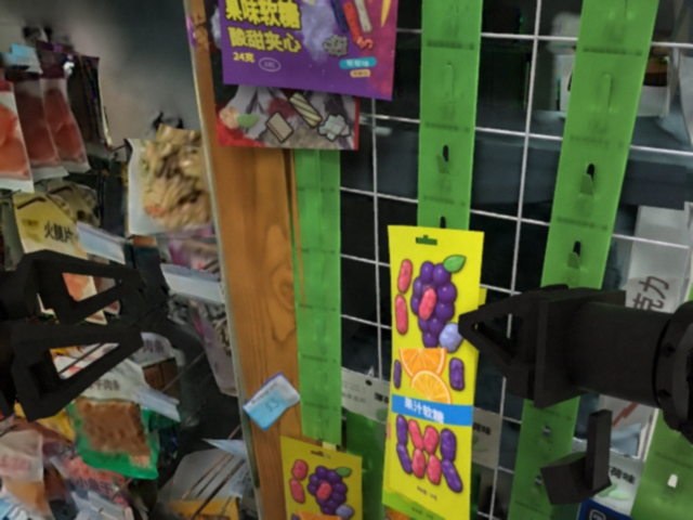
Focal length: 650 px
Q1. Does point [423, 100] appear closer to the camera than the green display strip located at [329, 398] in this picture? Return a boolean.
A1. true

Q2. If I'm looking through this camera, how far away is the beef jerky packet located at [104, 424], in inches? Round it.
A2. 48in

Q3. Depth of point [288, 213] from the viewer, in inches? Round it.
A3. 23in

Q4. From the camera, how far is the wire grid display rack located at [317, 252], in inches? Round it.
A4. 24in

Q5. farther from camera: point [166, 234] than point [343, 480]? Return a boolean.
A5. true

